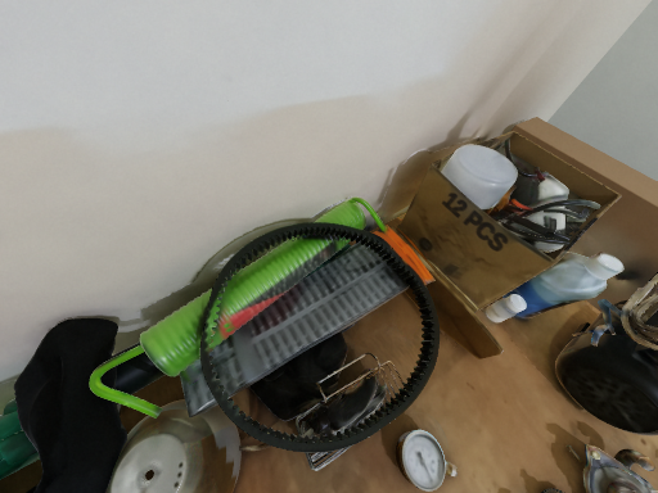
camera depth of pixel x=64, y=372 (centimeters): 23
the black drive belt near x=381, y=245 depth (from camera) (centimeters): 36
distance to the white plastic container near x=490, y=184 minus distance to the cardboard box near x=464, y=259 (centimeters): -6
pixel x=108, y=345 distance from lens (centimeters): 26
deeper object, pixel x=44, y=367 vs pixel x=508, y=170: pixel x=508, y=170
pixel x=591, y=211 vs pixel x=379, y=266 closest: pixel x=379, y=266
